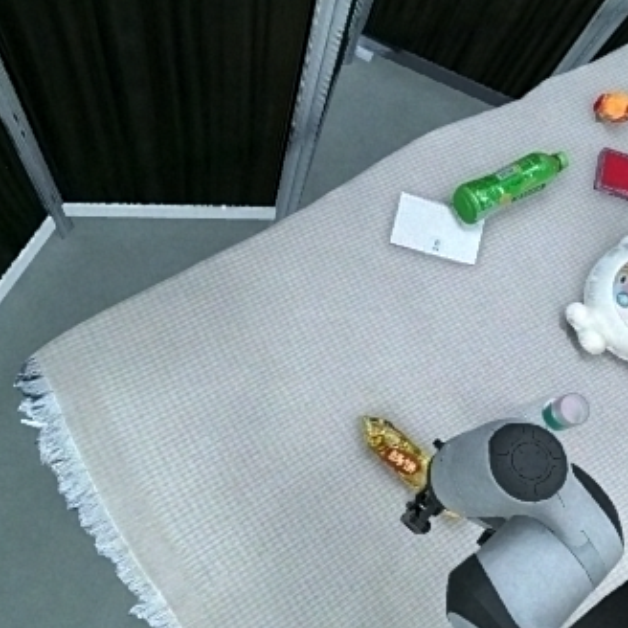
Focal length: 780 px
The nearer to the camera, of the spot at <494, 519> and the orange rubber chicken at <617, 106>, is the spot at <494, 519>.
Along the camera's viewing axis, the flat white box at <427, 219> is 125 cm out.
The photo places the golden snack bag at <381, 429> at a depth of 113 cm.
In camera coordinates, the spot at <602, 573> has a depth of 69 cm.
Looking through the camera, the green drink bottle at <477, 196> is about 120 cm away.
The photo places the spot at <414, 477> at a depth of 112 cm.
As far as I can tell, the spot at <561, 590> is 67 cm from the camera.
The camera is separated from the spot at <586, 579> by 68 cm.
